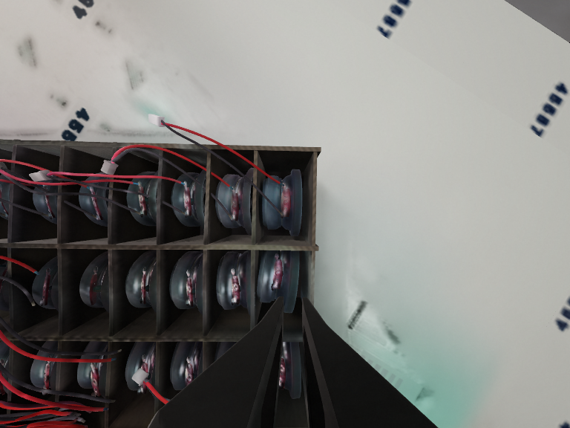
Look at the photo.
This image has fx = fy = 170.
Operator: please estimate depth for the spot at pixel (187, 61)
A rough figure will do.
Robot: 17 centimetres
Operator: How far away from the viewer does the spot at pixel (227, 214) sit? A rough figure will do.
Robot: 12 centimetres
Operator: Report the depth value at the spot at pixel (24, 41). A rough figure will do.
Robot: 17 centimetres
Operator: does the spot at pixel (550, 288) sit closer to the lens than the loudspeaker at pixel (144, 213) does
Reply YES or NO.
Robot: NO
